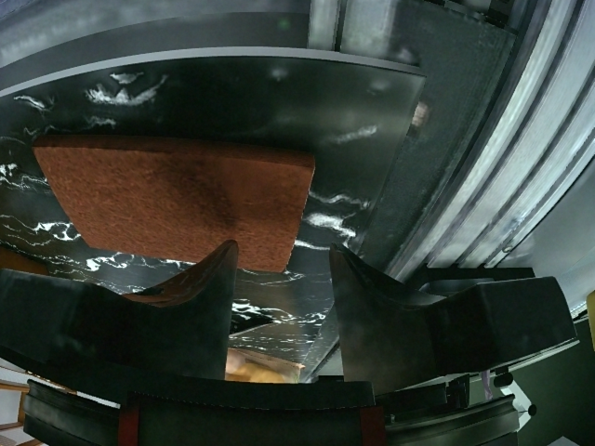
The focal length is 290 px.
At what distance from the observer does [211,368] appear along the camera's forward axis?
91 millimetres

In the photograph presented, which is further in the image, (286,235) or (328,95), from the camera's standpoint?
(286,235)

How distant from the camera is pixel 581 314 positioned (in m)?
0.407

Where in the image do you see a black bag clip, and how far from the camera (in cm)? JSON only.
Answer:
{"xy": [250, 323], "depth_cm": 31.8}

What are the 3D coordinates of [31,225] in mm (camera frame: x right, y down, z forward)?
(-233, 2, 177)

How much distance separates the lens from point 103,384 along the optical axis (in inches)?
1.01

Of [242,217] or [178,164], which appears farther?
[242,217]

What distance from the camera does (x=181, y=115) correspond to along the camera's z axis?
0.110 metres

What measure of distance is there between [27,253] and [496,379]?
4.126ft

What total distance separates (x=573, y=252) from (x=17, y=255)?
59.0 centimetres

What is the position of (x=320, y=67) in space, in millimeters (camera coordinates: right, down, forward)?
(8, -57, 94)

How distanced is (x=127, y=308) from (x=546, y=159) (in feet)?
0.630

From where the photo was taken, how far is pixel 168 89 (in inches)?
3.92

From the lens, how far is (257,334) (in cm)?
37.0

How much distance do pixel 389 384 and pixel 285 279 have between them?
0.167 meters

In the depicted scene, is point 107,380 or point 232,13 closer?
point 107,380

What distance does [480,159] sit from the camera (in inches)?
4.81

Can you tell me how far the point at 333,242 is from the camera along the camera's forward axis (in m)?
0.144
